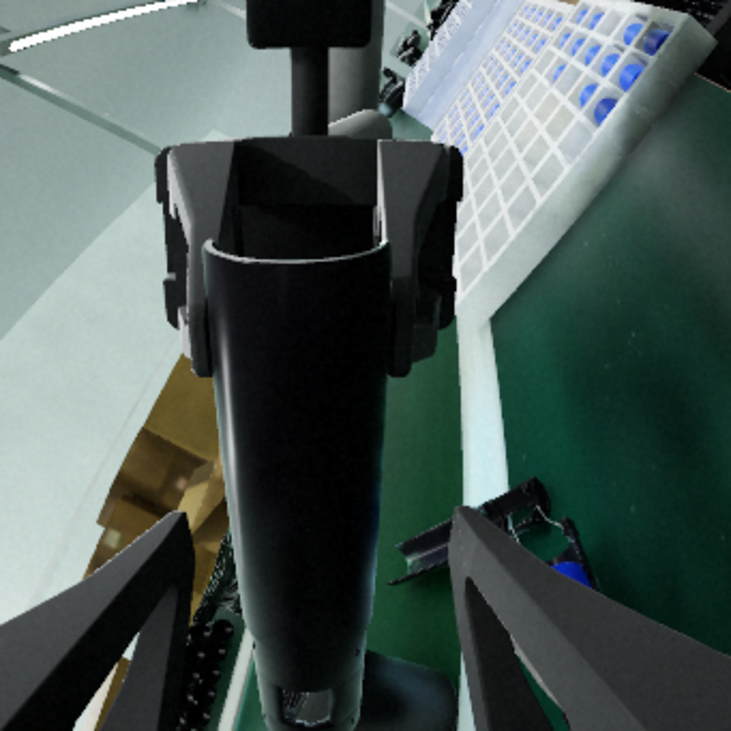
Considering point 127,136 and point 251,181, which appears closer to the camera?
point 251,181

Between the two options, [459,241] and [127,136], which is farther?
[127,136]

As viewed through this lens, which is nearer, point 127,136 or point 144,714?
point 144,714

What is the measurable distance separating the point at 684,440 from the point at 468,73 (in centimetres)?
95.6

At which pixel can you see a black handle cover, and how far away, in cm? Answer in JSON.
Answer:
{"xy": [322, 453], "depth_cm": 10.5}

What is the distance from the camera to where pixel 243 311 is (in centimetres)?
9.3

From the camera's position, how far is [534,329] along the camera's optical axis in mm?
456

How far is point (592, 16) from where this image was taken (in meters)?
0.543

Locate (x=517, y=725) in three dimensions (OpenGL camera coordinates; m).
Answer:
(0.028, -0.063, -0.084)

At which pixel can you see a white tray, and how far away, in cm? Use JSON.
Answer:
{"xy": [515, 176], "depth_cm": 56.7}

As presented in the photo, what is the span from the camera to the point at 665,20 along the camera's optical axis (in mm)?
372

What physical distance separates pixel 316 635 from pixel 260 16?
0.181 meters

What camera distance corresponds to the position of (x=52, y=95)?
1.228m

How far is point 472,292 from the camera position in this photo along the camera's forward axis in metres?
0.526

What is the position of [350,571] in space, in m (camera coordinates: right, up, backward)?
(-0.003, -0.046, -0.122)

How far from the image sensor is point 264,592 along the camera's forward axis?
0.123m

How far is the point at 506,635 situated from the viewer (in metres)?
0.096

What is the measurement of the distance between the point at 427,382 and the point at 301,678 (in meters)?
0.494

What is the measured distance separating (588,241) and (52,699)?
0.466 meters
